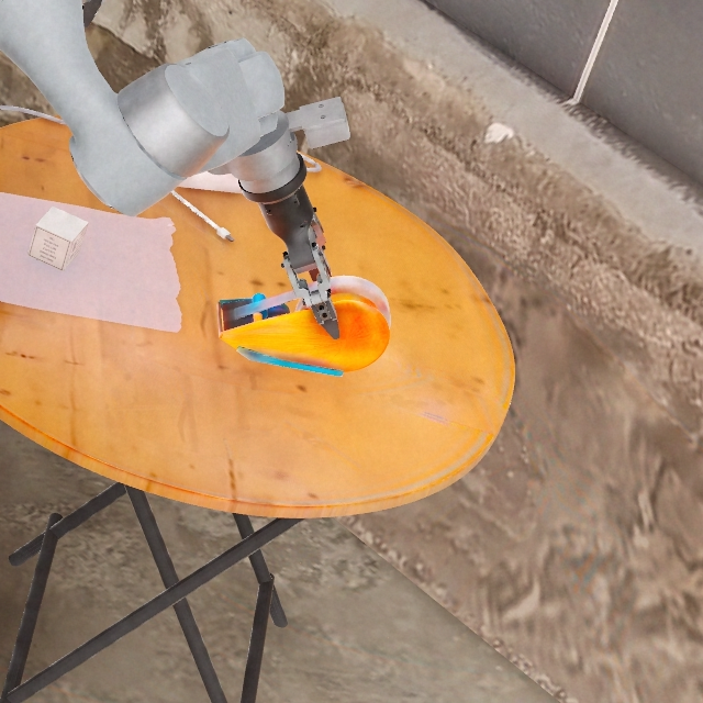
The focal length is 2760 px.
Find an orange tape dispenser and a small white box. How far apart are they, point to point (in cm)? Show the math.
Orange tape dispenser: pixel (253, 319), depth ≈ 283.0 cm
Small white box: pixel (68, 236), depth ≈ 289.7 cm
Gap in the image plane ≈ 21.5 cm
Depth gap = 289.7 - 283.0 = 6.7 cm
Distance = sqrt(gap in the image plane^2 + depth gap^2) = sqrt(21.5^2 + 6.7^2) = 22.5 cm
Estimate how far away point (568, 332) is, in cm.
332.5
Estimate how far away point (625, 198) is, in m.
3.284
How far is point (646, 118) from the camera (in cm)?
331.0
